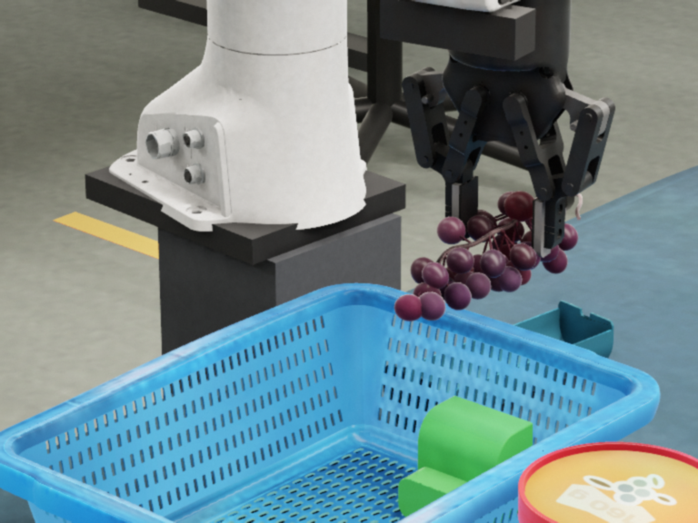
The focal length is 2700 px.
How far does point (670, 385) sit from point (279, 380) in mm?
304

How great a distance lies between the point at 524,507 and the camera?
4.792 feet

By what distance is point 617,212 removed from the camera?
2190 mm

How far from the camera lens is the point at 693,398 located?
6.121ft

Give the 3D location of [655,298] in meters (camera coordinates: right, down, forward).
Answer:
(0.230, 0.028, 2.027)

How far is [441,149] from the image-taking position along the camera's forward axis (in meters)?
1.690

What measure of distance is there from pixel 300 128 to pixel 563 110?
0.491 metres

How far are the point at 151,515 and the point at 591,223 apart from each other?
2.497ft

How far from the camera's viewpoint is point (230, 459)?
171.3 cm

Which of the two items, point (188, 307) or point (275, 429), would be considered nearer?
point (275, 429)

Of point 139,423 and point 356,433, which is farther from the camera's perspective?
point 356,433

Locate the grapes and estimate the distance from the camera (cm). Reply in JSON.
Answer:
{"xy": [502, 269], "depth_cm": 164.3}

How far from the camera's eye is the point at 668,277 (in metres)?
2.064

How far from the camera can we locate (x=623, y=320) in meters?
1.989

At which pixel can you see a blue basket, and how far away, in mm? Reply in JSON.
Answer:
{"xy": [620, 406], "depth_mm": 1619}

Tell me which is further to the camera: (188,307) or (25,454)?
(188,307)

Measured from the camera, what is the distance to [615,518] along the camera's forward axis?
1451 millimetres

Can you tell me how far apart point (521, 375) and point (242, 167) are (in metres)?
0.462

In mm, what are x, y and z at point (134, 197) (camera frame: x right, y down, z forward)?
(-174, -52, 2180)
